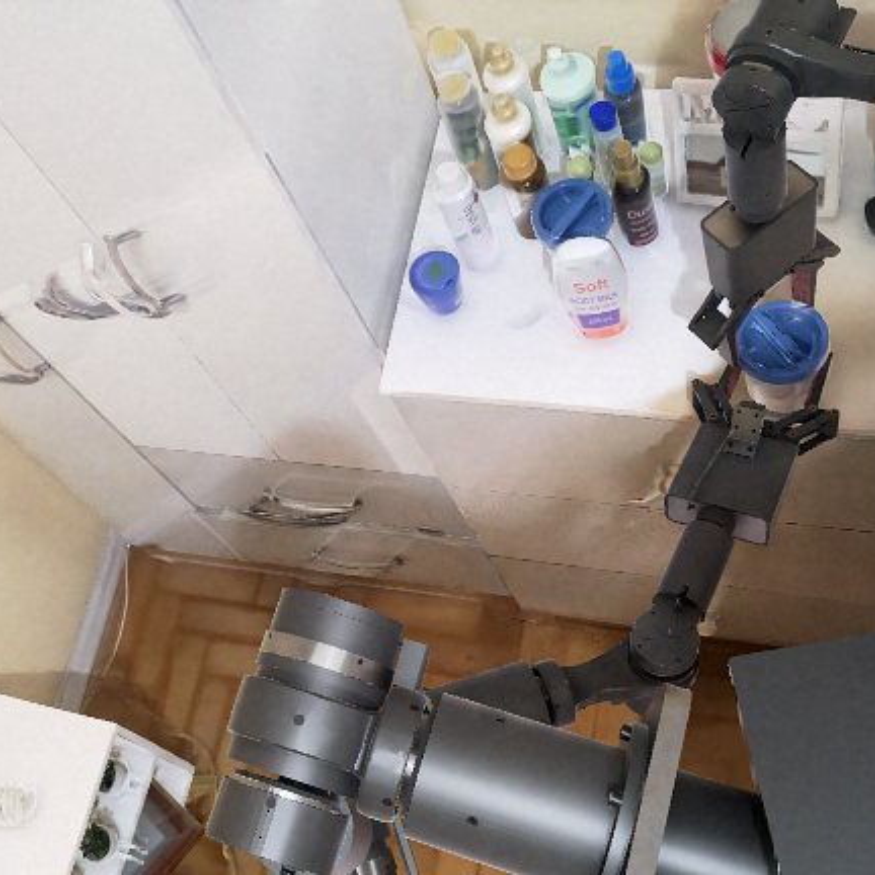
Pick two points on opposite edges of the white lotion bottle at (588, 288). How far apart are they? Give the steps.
Physical size ~ 7.6 cm
Endpoints: (554, 288), (629, 288)
Size in the image = 629 - 554 = 75 px
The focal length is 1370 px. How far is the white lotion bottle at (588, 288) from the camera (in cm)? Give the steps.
Distance = focal length * physical size / size in the image = 1370 * 7.6 / 75 = 138.8 cm
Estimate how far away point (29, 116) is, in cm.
129.0
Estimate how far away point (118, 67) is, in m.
1.18
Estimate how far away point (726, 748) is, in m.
2.18
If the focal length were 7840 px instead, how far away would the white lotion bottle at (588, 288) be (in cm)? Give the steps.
Distance = focal length * physical size / size in the image = 7840 * 7.6 / 75 = 794.5 cm
